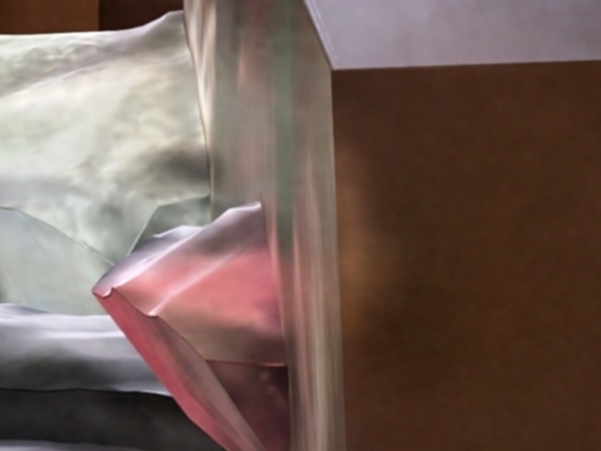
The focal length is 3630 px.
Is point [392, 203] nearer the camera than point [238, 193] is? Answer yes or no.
Yes
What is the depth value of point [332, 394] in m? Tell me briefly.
0.441 meters, roughly.
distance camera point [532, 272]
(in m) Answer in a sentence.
The depth is 0.425 meters.
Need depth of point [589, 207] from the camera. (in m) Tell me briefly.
Around 0.424 meters.
